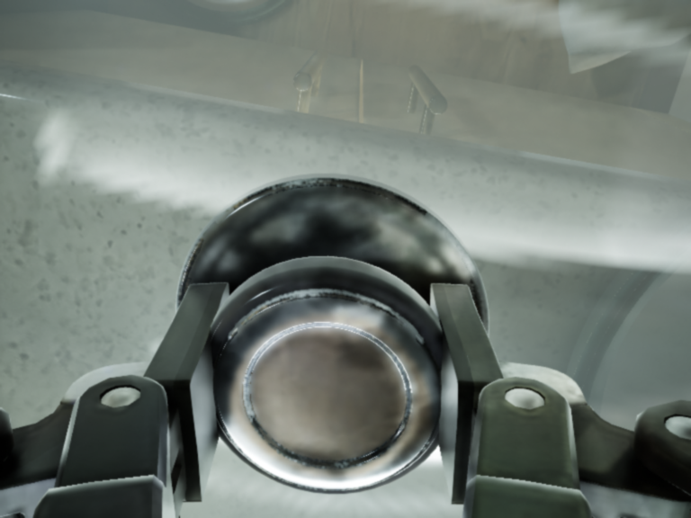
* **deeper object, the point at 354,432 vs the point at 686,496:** The point at 354,432
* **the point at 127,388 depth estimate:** 9.0 centimetres
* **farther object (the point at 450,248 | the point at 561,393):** The point at 450,248
